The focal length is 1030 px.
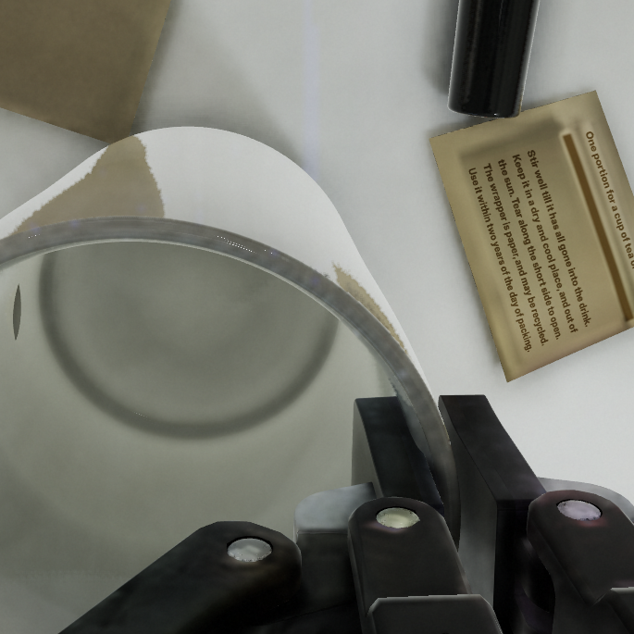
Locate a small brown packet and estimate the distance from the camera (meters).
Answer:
[548, 250], 0.277 meters

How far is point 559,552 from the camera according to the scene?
4.66 inches

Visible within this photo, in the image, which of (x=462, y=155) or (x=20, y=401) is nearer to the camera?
(x=20, y=401)

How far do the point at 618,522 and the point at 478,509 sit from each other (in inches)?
0.93

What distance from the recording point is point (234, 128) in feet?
0.863

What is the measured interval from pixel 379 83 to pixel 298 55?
0.86 inches

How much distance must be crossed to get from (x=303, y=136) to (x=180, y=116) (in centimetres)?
3.2

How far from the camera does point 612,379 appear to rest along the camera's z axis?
29.7 cm

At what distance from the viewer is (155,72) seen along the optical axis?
25.6cm

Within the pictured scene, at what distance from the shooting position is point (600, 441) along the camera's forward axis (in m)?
0.303

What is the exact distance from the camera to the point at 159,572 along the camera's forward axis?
0.112m

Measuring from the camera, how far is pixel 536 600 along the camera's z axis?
0.128m

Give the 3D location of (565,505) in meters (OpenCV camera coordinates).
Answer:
(0.030, 0.023, 0.127)

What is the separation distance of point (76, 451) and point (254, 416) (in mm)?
51

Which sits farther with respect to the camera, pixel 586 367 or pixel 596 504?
pixel 586 367

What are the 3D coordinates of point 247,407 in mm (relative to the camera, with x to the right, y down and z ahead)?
(-18, 23, 266)

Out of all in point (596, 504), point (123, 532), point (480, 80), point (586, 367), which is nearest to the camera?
point (596, 504)

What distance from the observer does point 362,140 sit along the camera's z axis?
0.877ft
